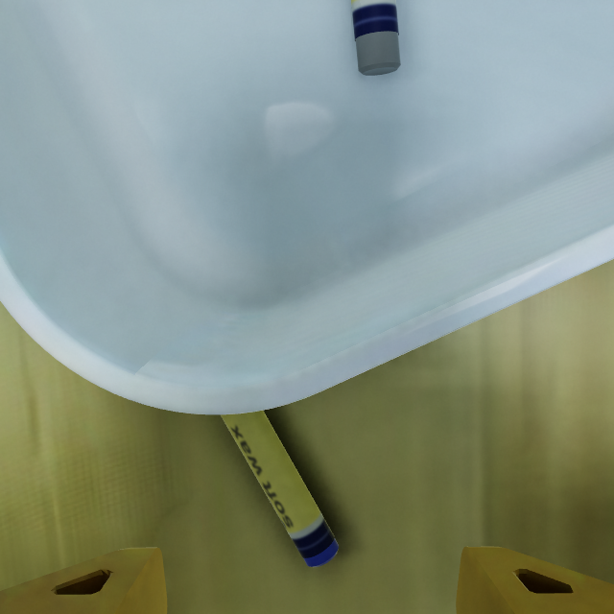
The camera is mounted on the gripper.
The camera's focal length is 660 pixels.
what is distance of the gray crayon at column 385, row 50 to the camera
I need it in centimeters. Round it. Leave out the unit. 15
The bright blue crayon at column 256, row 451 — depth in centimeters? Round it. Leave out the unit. 17
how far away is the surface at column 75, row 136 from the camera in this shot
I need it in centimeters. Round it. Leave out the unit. 16
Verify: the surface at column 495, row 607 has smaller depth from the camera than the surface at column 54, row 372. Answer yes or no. yes
